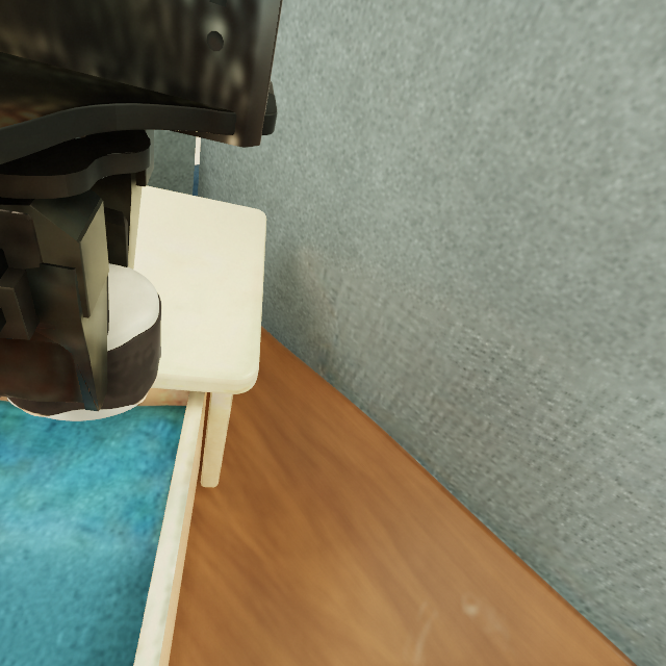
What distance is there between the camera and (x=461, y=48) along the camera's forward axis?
0.18 m

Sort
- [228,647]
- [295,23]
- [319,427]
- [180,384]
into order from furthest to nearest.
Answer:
[319,427]
[295,23]
[228,647]
[180,384]

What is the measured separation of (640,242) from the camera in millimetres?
160

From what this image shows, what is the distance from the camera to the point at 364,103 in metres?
0.22

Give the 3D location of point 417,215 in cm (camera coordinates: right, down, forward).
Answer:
(4.6, -6.4, 22.0)

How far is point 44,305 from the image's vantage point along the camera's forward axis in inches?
2.20

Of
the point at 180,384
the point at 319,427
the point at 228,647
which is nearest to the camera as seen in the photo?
the point at 180,384

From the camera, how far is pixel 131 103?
1.85 inches

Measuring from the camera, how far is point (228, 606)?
19.4 cm

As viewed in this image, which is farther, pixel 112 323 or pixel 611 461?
pixel 611 461

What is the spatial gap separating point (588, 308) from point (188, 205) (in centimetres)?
22.7

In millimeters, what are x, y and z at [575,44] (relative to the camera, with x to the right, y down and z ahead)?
(92, -109, 151)

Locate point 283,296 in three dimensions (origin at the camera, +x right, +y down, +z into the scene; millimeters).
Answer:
(-40, -30, 323)

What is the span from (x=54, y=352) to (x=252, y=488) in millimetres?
188

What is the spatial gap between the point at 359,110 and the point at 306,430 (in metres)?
0.20

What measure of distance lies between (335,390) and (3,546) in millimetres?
211

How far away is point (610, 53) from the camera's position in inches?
5.74

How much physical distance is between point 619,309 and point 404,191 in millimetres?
118

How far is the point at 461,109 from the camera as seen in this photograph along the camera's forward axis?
0.19 metres

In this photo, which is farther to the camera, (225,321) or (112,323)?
(225,321)

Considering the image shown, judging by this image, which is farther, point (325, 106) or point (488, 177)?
point (325, 106)

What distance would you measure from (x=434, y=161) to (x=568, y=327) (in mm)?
104

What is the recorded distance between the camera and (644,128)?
14.7 centimetres
